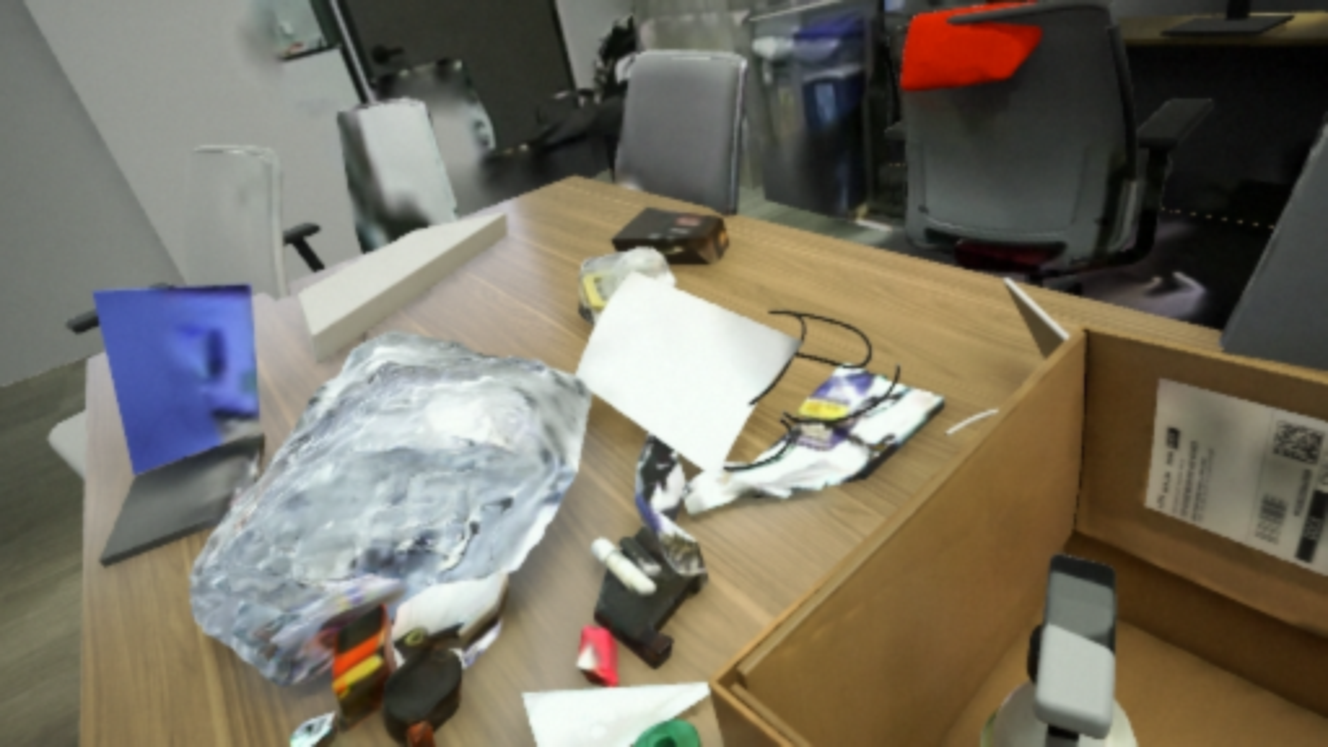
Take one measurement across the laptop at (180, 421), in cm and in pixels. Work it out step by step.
Real size: about 34.0 cm
Endpoints: (178, 288), (183, 539)
Size in pixels = sqrt((183 - 178)^2 + (539 - 288)^2) = 251 px
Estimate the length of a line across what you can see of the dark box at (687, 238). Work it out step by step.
Real size: about 21.3 cm
Endpoints: (620, 230), (728, 244)
Size in pixels = sqrt((728 - 620)^2 + (244 - 230)^2) = 109 px
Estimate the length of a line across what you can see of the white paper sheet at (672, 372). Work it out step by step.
Real size: about 17.3 cm
Endpoints: (638, 425), (716, 306)
Size in pixels = sqrt((716 - 638)^2 + (425 - 306)^2) = 142 px
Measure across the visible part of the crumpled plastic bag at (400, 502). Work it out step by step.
Real size: about 40.2 cm
Endpoints: (271, 679), (506, 358)
Size in pixels = sqrt((506 - 271)^2 + (679 - 358)^2) = 398 px
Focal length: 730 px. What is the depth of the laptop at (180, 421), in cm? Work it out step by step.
Distance = focal length * real size / size in pixels = 730 * 34.0 / 251 = 98.9 cm
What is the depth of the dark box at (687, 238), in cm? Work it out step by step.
Distance = focal length * real size / size in pixels = 730 * 21.3 / 109 = 142.7 cm
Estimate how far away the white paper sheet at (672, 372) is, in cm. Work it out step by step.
Distance = focal length * real size / size in pixels = 730 * 17.3 / 142 = 88.9 cm
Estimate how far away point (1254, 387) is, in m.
0.427
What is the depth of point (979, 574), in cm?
45.0
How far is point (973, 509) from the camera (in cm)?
42.1
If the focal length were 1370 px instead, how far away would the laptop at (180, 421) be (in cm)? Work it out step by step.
Distance = focal length * real size / size in pixels = 1370 * 34.0 / 251 = 185.6 cm
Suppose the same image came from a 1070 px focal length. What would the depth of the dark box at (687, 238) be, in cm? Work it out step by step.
Distance = focal length * real size / size in pixels = 1070 * 21.3 / 109 = 209.1 cm
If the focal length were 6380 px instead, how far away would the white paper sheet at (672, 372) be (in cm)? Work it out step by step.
Distance = focal length * real size / size in pixels = 6380 * 17.3 / 142 = 777.3 cm
